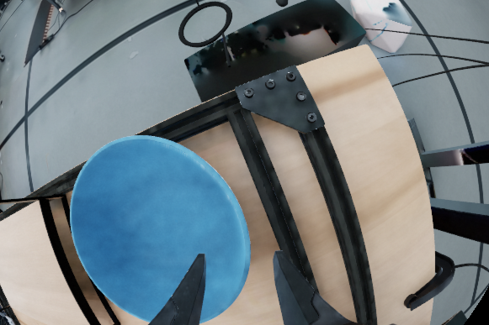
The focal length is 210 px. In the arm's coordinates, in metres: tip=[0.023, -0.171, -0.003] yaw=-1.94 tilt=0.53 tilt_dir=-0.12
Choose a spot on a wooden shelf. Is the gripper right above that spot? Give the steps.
Wooden shelf: at (16, 244)
Where the gripper would land: (244, 249)
Gap right in the image ≈ -0.352 m
Gap up in the image ≈ -0.086 m (measured in the arm's xy plane; from this camera angle, the point appears above the landing spot)
Image right, in the arm's axes = (cos(yaw), sin(yaw)) = (cos(-1.94), sin(-1.94)) = (-0.361, -0.933)
Image up, in the arm's axes = (-sin(yaw), cos(yaw)) = (0.933, -0.361)
Move = gap right × image right + gap up × image up = -0.352 × (-0.361, -0.933) + (-0.086) × (0.933, -0.361) = (0.047, 0.359) m
Goal = tip + move = (0.023, -0.171) + (0.047, 0.359) = (0.070, 0.188) m
Distance to move = √(0.047² + 0.359²) = 0.362 m
Lined up (within 0.02 m)? 0.362 ≥ 0.02, so no
